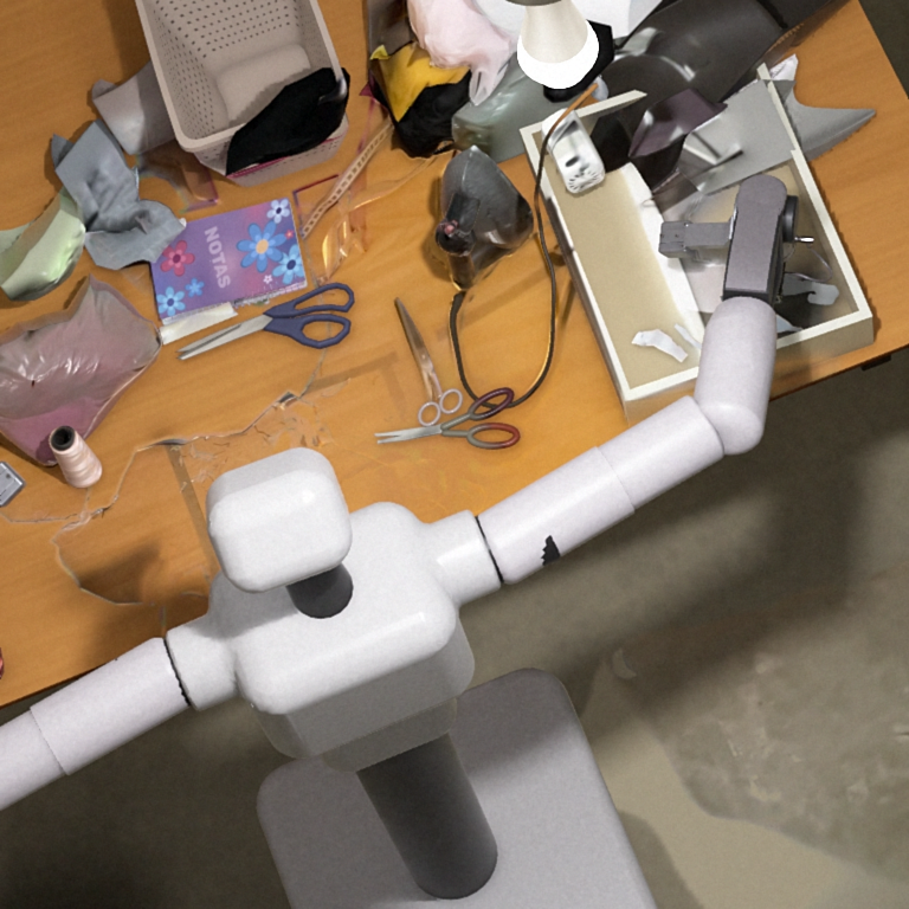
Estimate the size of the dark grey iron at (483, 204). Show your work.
True size ~ 12.7 cm
Opposite edges: (436, 243), (512, 182)
Size in pixels = sqrt((512 - 436)**2 + (243 - 182)**2) = 97 px
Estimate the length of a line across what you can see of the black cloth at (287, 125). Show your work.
True size ~ 8.1 cm
Opposite edges: (273, 98), (301, 153)
Size in pixels = sqrt((301 - 273)**2 + (153 - 98)**2) = 62 px
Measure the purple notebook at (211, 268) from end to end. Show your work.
True size ~ 20.6 cm
Opposite edges: (156, 291), (296, 234)
Size in pixels = sqrt((296 - 156)**2 + (291 - 234)**2) = 151 px
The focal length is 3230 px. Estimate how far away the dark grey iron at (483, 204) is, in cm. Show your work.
Depth = focal length * true size / size in pixels = 3230 * 12.7 / 97 = 422.9 cm
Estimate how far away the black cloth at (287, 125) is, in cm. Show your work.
Depth = focal length * true size / size in pixels = 3230 * 8.1 / 62 = 422.0 cm
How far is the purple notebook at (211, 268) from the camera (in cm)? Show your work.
Depth = focal length * true size / size in pixels = 3230 * 20.6 / 151 = 440.6 cm
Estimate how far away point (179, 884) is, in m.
4.875
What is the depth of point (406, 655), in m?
3.629
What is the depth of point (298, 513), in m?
3.479
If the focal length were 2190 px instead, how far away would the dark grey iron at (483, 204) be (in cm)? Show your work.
Depth = focal length * true size / size in pixels = 2190 * 12.7 / 97 = 286.7 cm
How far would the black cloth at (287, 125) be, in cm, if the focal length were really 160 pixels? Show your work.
Depth = focal length * true size / size in pixels = 160 * 8.1 / 62 = 20.9 cm
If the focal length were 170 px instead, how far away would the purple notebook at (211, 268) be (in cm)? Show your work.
Depth = focal length * true size / size in pixels = 170 * 20.6 / 151 = 23.2 cm
